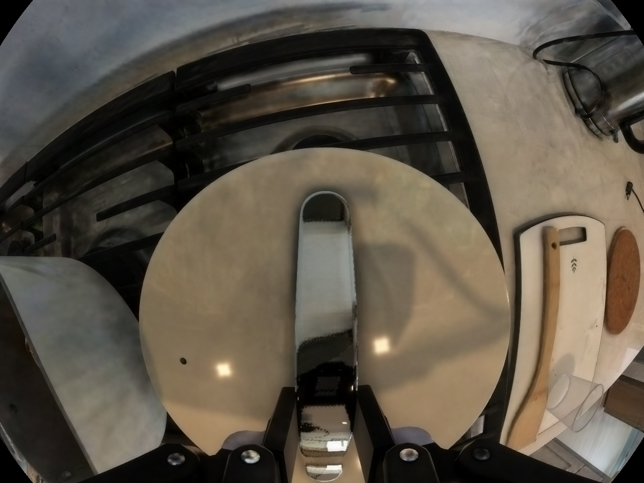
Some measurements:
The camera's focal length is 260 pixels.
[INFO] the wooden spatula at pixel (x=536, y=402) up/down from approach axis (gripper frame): 132 mm down
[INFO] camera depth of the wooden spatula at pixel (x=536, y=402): 199 mm
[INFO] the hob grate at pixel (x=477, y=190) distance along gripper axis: 84 mm
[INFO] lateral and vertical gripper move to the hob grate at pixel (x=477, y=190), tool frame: 120 mm to the right; 108 mm up
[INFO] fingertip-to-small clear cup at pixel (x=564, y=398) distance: 329 mm
